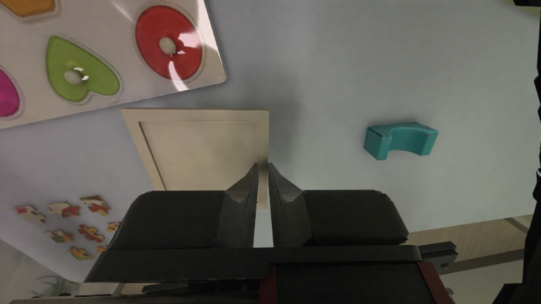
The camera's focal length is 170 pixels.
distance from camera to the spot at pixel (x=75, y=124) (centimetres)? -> 19.3
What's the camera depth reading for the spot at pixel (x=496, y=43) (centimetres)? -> 16.6
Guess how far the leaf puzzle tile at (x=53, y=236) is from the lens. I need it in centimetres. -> 28.3
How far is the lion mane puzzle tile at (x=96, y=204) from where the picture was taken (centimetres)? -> 25.0
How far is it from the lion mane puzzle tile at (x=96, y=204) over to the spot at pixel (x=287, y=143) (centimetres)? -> 30.1
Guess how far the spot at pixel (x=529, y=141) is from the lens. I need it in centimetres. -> 22.2
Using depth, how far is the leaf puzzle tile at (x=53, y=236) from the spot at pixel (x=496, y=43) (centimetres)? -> 65.9
